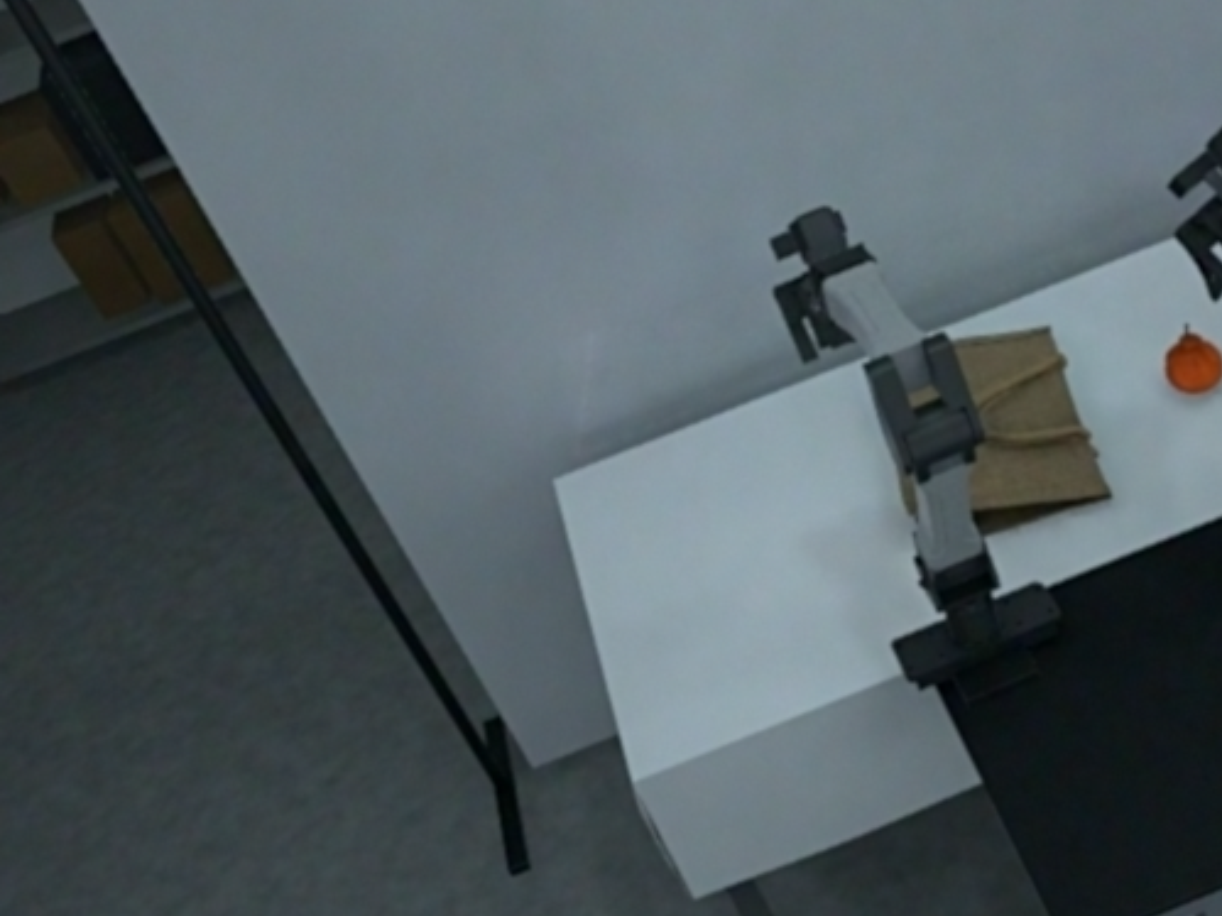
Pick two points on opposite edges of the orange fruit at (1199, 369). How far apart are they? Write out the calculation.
Physical size ≈ 8.6 cm
Edges: (1168, 347), (1219, 383)
Size in pixels = √((1219 − 1168)² + (383 − 347)²) = 62 px
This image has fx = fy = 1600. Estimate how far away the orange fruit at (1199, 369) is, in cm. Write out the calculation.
Distance from the camera = focal length × physical size / size in pixels = 1600 × 8.6 / 62 = 221.9 cm
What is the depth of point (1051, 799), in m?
1.751
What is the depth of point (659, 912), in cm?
280.6
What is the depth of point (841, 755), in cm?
210.5
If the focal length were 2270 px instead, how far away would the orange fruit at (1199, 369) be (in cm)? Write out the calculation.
Distance from the camera = focal length × physical size / size in pixels = 2270 × 8.6 / 62 = 314.9 cm
